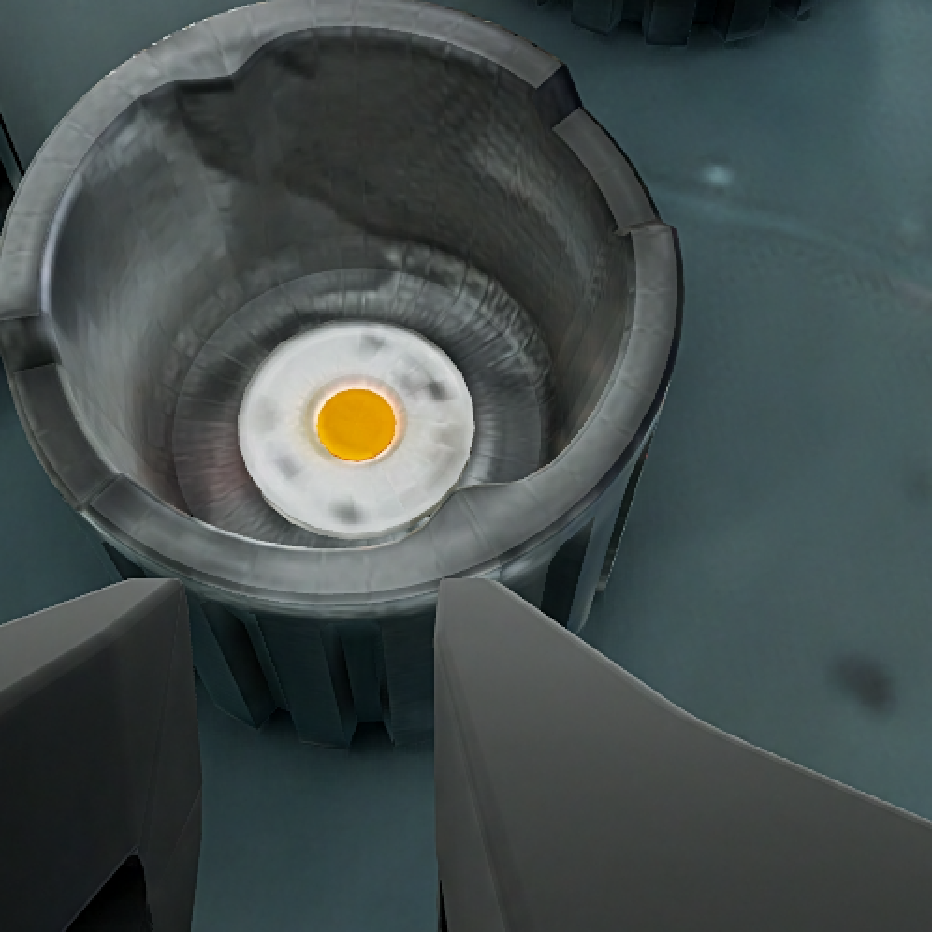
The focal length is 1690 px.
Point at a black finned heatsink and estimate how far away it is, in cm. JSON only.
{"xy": [219, 401], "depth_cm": 18.2}
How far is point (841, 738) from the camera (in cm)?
19.1
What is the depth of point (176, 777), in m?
0.079
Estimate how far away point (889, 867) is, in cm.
3.4
